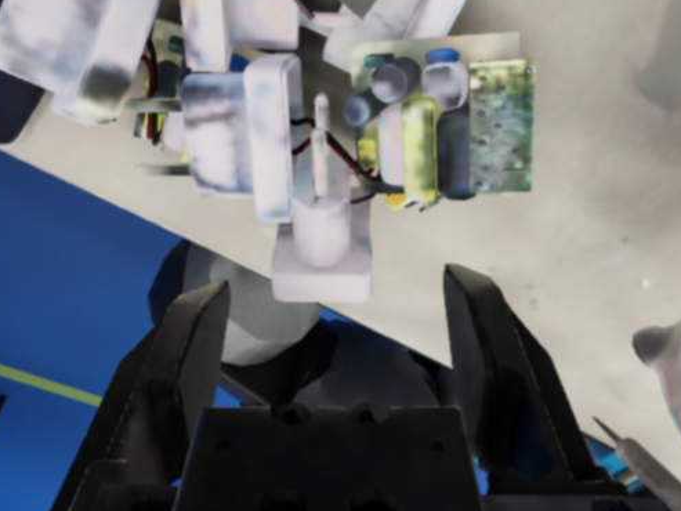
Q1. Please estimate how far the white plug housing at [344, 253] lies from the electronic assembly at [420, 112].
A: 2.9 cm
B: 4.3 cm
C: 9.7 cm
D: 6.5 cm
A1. B: 4.3 cm

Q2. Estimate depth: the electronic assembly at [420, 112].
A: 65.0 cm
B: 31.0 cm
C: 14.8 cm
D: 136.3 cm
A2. C: 14.8 cm

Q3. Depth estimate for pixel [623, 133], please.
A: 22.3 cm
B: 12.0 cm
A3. A: 22.3 cm

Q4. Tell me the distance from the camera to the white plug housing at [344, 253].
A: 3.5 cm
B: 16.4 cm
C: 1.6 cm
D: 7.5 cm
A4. B: 16.4 cm

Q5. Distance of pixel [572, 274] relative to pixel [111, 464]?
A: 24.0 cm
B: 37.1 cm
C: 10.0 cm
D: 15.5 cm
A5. A: 24.0 cm

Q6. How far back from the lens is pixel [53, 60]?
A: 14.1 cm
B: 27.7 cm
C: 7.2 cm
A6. A: 14.1 cm

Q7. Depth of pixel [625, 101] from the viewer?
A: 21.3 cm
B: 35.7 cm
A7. A: 21.3 cm

